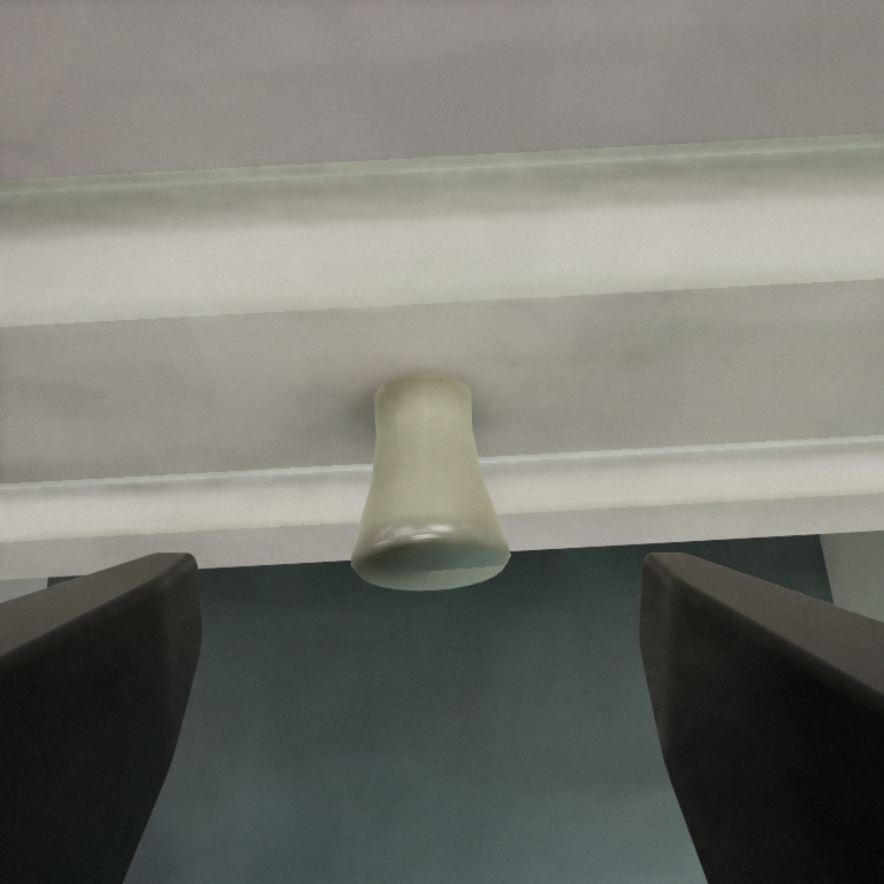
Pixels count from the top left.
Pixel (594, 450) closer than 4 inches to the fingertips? yep
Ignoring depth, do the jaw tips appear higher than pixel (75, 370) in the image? Nope.
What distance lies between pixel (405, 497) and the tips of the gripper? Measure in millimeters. Distance is 17 millimeters.
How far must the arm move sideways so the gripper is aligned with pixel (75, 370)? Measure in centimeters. Around 4.1 centimeters to the left.
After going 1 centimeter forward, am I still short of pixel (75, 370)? yep
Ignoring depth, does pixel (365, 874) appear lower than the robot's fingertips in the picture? Yep.
